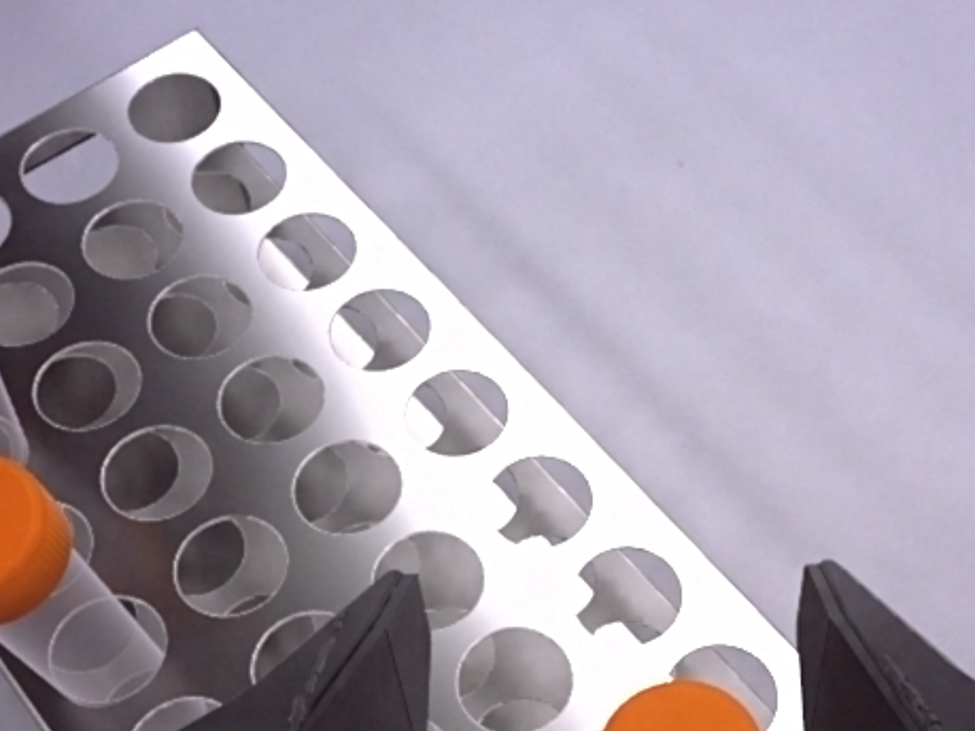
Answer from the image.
Give the distance from the end effector fingertips to point [880, 496]. Roughly is fine.
Answer: Around 9 inches, I'd say.
Is point [236, 406] left or right of the robot hand?
Answer: Left, that's it.
Report the depth value at point [45, 315]. Roughly is fine.
Answer: 14 inches, roughly.
right shift needed to reach point [45, 315]? Reply YES or NO.
Answer: NO
